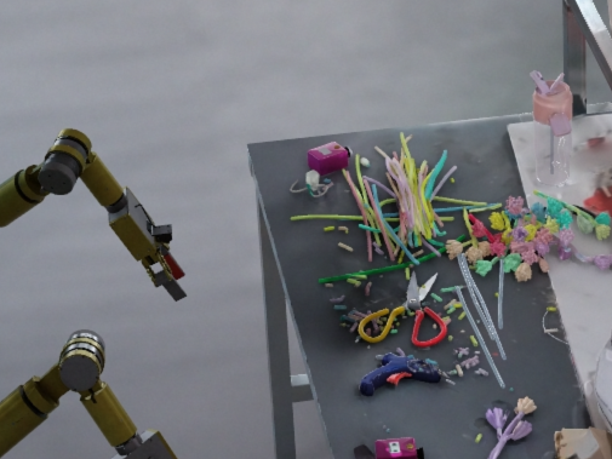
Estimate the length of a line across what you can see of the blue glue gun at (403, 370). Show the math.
True span ≈ 12.8 cm
Opposite edges: (363, 376), (438, 366)
Span in pixels = √((438 - 363)² + (376 - 366)²) = 76 px
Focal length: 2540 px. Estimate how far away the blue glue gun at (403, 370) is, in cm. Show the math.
Distance = focal length × true span / span in pixels = 2540 × 12.8 / 76 = 427.8 cm
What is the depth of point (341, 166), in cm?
478.6
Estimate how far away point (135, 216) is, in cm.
443.0
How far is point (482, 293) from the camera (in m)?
4.414
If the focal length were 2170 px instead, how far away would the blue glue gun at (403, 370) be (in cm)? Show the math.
Distance = focal length × true span / span in pixels = 2170 × 12.8 / 76 = 365.5 cm
